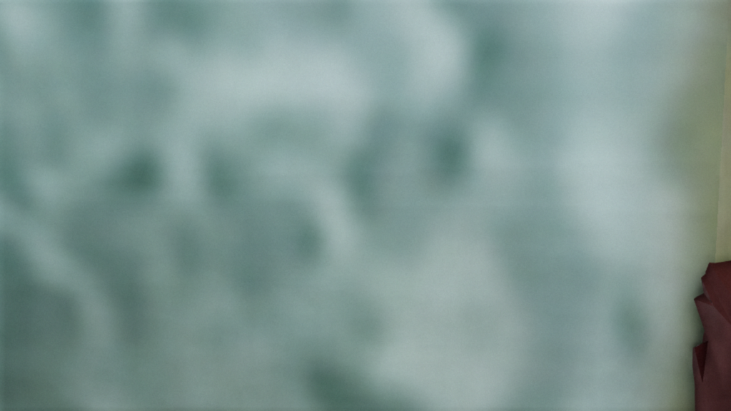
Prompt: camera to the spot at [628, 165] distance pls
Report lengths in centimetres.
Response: 7 cm

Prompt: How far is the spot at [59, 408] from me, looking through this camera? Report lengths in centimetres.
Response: 8 cm

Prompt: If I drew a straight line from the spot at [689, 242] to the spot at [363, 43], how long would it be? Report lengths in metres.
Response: 0.03 m

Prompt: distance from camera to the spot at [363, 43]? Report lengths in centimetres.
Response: 7 cm

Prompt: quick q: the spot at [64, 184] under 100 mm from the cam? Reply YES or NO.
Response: YES

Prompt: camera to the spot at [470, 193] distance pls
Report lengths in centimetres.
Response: 7 cm

